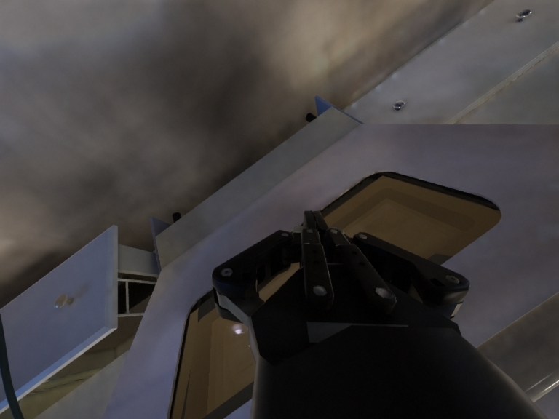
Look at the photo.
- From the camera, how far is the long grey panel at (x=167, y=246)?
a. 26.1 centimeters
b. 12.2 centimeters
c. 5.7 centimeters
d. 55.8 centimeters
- d.
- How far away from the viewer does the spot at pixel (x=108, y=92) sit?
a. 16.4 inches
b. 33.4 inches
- a.
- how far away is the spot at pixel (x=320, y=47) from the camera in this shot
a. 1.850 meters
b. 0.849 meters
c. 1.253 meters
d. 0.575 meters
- d.
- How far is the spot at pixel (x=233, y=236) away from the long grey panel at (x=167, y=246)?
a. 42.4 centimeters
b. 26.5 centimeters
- b.
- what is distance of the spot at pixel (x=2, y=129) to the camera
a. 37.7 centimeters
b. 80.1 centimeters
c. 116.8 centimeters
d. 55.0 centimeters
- a.
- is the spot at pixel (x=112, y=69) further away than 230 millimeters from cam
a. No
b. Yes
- b.
